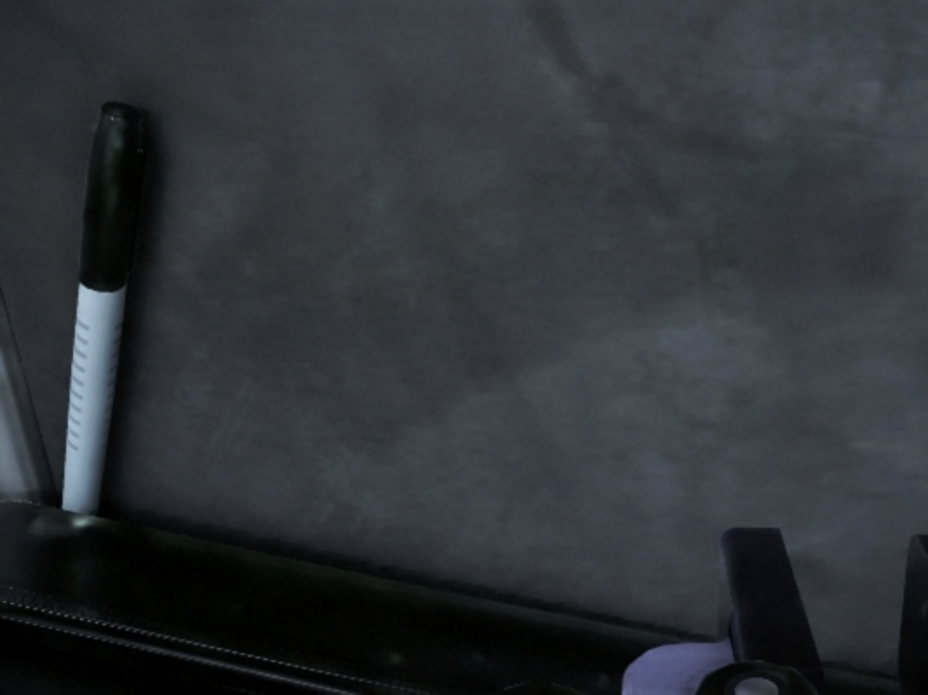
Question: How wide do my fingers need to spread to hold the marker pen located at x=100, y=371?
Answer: About 11 mm.

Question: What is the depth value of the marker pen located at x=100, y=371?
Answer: About 353 mm.

